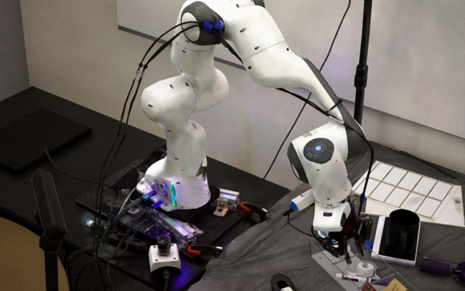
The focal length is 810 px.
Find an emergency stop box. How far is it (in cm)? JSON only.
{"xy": [167, 253], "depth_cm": 216.9}
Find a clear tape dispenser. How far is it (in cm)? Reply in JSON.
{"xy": [369, 268], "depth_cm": 218.1}
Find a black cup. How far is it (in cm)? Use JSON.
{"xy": [396, 240], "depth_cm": 222.5}
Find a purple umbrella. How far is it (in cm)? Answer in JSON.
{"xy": [437, 268], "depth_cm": 219.4}
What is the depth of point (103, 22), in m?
3.378
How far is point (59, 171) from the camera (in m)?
2.611
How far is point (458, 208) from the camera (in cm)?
247.5
